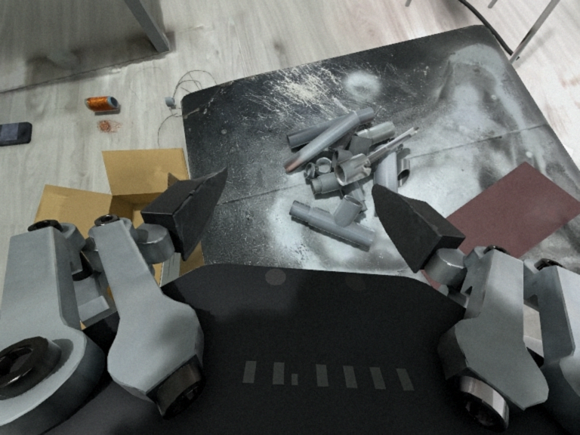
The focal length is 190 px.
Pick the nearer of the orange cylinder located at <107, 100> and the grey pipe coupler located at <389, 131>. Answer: the grey pipe coupler
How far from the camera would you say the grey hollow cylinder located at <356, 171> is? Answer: approximately 0.238 m
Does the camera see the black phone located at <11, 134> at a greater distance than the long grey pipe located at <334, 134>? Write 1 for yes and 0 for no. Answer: 1
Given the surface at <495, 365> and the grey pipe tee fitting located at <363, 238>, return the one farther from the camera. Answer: the grey pipe tee fitting located at <363, 238>
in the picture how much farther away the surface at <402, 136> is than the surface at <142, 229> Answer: approximately 0.200 m
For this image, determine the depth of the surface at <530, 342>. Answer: approximately 0.303 m
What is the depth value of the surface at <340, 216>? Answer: approximately 0.247 m
